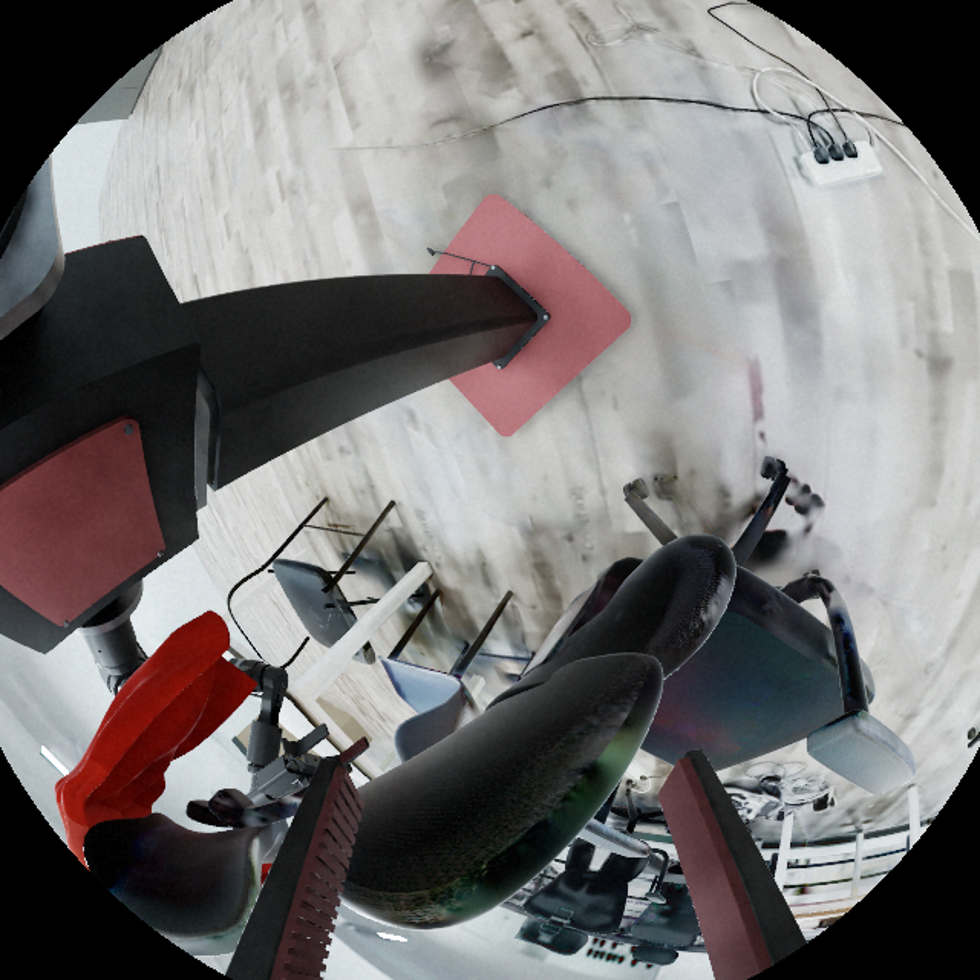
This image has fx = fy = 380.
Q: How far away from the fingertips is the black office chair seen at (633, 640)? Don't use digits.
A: Thirty-six centimetres
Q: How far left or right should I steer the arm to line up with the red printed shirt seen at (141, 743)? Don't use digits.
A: Thirty-four centimetres to the left
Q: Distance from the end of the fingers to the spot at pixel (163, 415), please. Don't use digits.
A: Twenty-nine centimetres
